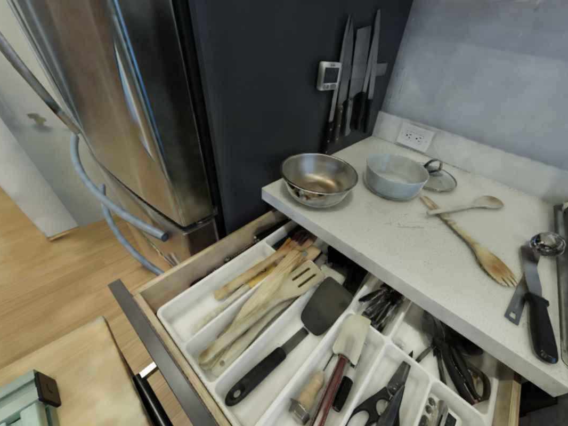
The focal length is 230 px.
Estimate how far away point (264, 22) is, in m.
0.413
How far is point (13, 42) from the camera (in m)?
1.045
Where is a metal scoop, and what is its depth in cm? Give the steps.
Location: (545, 248)
Endpoints: (539, 232), (552, 256)
Apparent size = √((552 − 539)² + (256 − 232)²) = 27 px
Actual size ≈ 6.2 cm
Depth = focal length × actual size / apparent size = 230 × 6.2 / 27 = 52.8 cm
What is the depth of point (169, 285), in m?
0.494
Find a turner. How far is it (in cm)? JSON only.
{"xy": [326, 296], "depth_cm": 51.9}
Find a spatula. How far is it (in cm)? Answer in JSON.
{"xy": [347, 334], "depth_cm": 46.8}
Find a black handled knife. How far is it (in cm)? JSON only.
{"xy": [540, 334], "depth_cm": 37.3}
